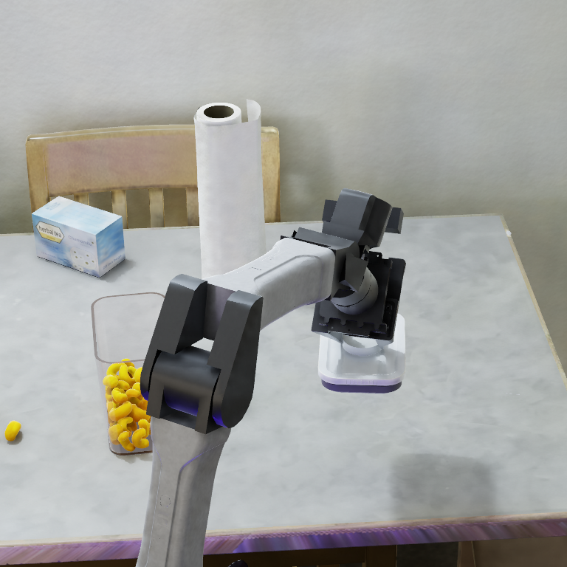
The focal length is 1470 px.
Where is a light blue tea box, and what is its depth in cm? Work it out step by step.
Location: (97, 235)
Opposite edges: (32, 222), (124, 251)
Size in pixels = sqrt((124 - 32)^2 + (251 - 222)^2) = 96 px
Real size ≈ 15.1 cm
Distance from the camera = focal length * real size / size in pixels = 1470 * 15.1 / 96 = 231.2 cm
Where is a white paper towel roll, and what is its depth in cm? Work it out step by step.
Location: (221, 232)
Opposite edges: (197, 190), (262, 187)
Size in pixels = sqrt((262 - 197)^2 + (190 - 187)^2) = 65 px
Real size ≈ 9.7 cm
Distance from the camera = focal length * real size / size in pixels = 1470 * 9.7 / 65 = 219.4 cm
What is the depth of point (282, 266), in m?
1.465
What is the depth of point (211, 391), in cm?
135.0
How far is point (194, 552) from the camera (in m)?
1.422
